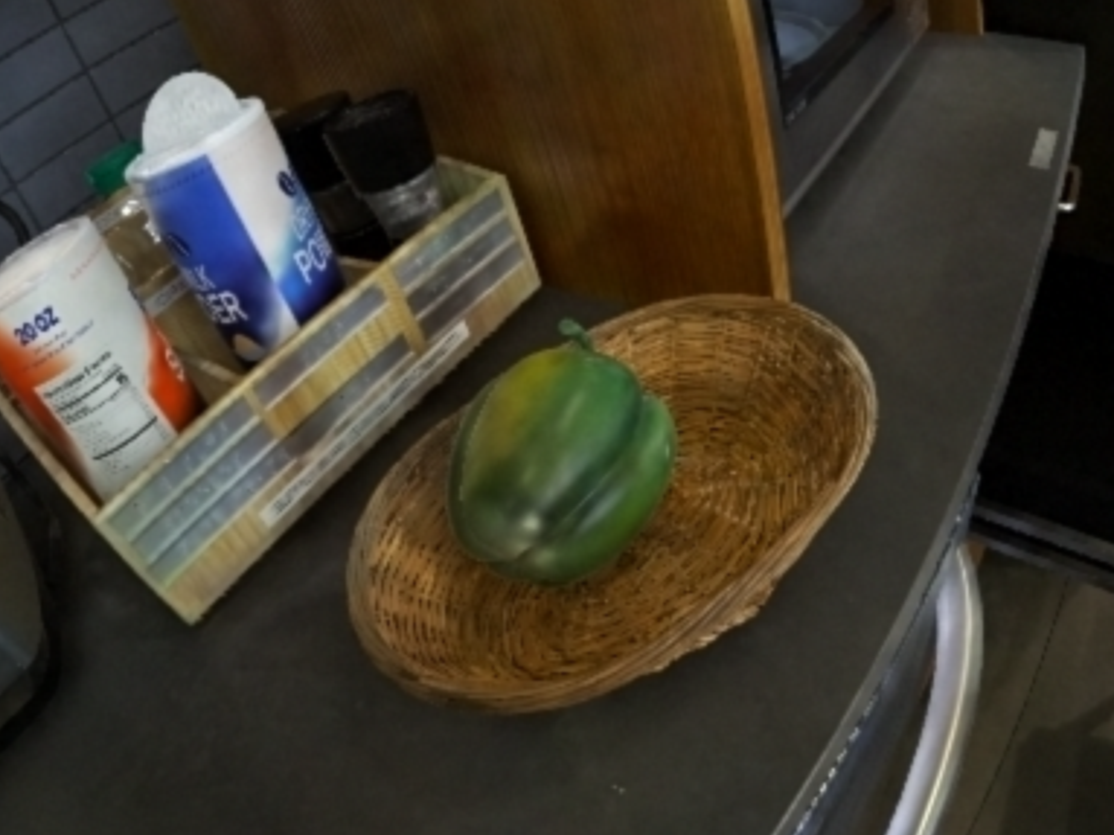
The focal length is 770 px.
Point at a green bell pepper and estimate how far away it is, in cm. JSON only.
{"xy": [568, 510], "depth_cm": 25.9}
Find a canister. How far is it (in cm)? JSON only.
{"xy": [56, 286], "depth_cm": 27.9}
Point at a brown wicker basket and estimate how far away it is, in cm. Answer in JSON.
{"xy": [725, 472], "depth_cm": 32.7}
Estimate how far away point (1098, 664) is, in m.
0.90
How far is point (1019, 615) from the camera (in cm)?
101.8
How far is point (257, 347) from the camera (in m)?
0.38
